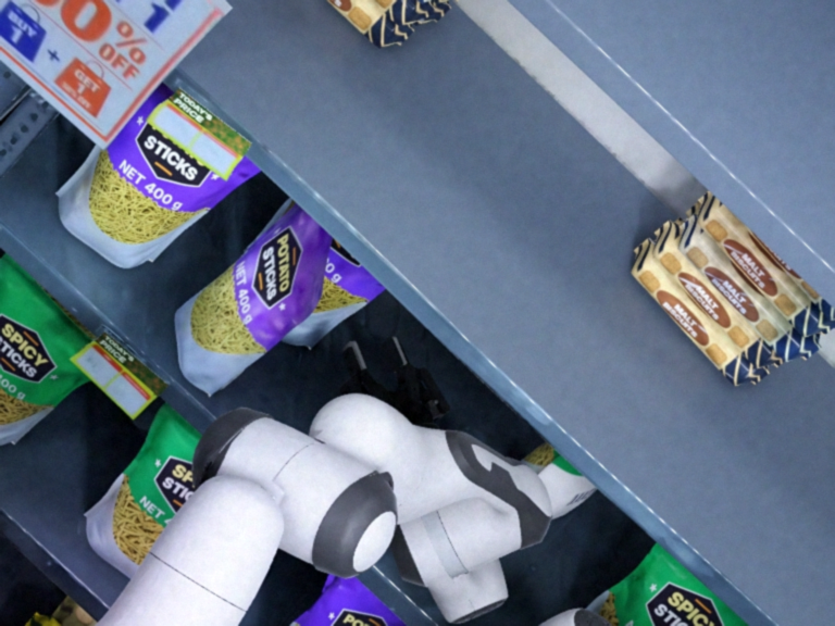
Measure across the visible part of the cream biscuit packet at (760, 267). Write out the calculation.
Real size ~ 19.9 cm
Opposite edges: (700, 205), (824, 334)
Size in the image = sqrt((824 - 700)**2 + (334 - 205)**2) = 179 px
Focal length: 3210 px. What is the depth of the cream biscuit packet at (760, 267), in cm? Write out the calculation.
Distance = focal length * real size / size in the image = 3210 * 19.9 / 179 = 356.9 cm
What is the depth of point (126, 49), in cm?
341.1
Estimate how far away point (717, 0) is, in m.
3.286
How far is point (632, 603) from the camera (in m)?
3.685
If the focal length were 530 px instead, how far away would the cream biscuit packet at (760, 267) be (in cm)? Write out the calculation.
Distance = focal length * real size / size in the image = 530 * 19.9 / 179 = 58.9 cm
